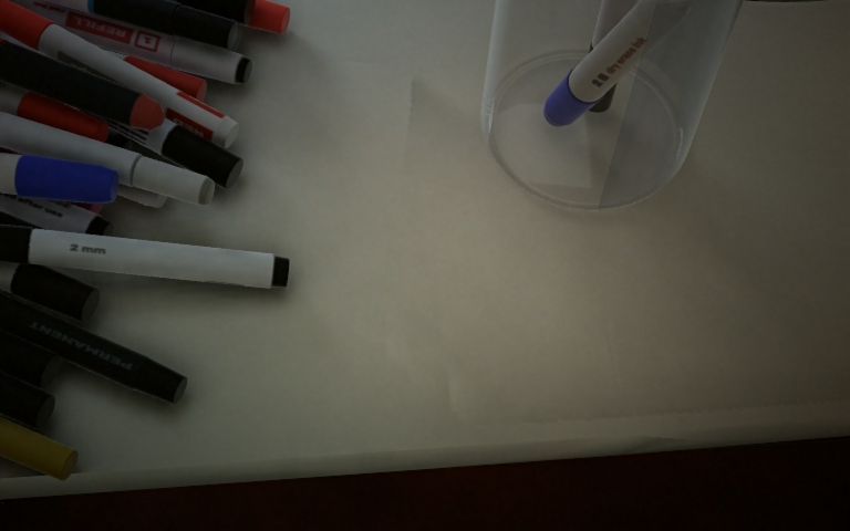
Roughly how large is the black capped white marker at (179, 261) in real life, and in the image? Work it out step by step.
Real size ≈ 10.9 cm
Opposite edges: (28, 245), (288, 273)
Apparent size = sqrt((288 - 28)^2 + (273 - 245)^2) = 262 px
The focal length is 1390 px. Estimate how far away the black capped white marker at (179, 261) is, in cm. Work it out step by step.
Depth = focal length * real size / apparent size = 1390 * 10.9 / 262 = 57.8 cm
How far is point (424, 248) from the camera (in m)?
0.619
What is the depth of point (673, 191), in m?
0.642
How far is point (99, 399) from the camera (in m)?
0.574
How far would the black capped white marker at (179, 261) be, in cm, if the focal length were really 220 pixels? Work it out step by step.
Depth = focal length * real size / apparent size = 220 * 10.9 / 262 = 9.2 cm
